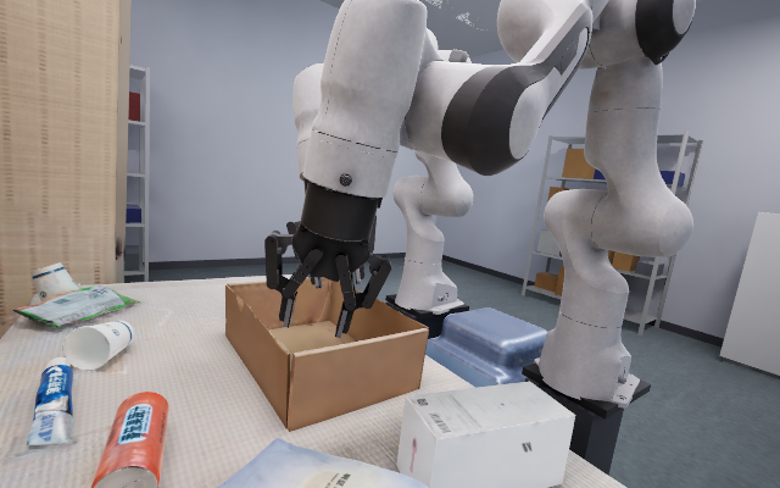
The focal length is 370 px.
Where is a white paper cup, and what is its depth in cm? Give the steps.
Position in the image: (99, 349)
Endpoints: (95, 324), (102, 365)
Size in the image = sqrt((102 - 95)^2 + (365 - 324)^2) = 42 px
Real size ≈ 7.4 cm
Distance from the camera = focal length * real size / size in the image = 370 * 7.4 / 42 = 65.2 cm
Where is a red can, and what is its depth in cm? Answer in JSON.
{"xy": [129, 458], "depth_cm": 38.1}
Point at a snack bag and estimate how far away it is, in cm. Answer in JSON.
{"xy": [53, 306], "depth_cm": 76.7}
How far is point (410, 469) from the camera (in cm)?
45.5
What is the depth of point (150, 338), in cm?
75.9
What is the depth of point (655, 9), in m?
0.494
